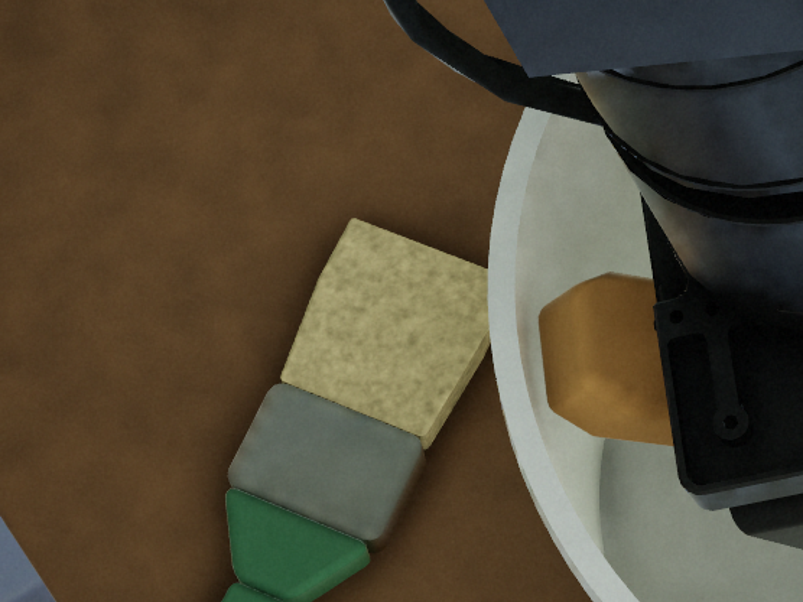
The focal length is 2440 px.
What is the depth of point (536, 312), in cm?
47.5
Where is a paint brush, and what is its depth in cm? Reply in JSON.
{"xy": [393, 400], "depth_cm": 57.0}
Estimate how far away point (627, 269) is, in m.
0.546
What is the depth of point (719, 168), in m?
0.337
